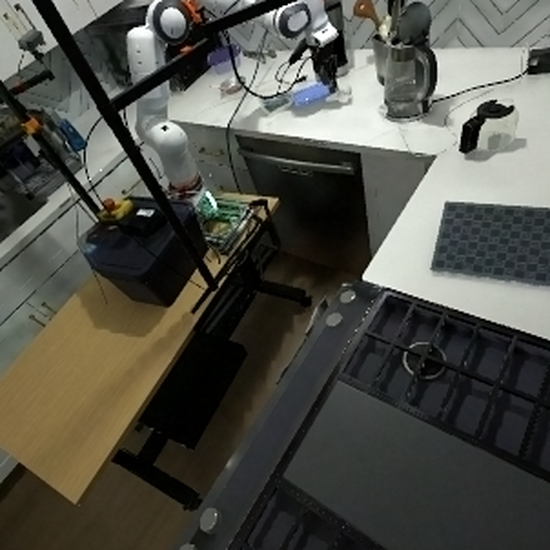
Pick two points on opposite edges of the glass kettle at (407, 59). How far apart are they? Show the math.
True size ≈ 15.6 cm
Opposite edges: (386, 59), (437, 59)
Apparent size = 437 - 386 = 51 px
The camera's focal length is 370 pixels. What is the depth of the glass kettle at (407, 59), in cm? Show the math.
Distance = focal length × true size / apparent size = 370 × 15.6 / 51 = 113.2 cm
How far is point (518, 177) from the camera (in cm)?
100.1
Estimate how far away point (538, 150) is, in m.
1.037
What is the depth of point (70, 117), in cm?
208.8
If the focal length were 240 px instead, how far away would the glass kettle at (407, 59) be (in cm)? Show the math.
Distance = focal length × true size / apparent size = 240 × 15.6 / 51 = 73.4 cm
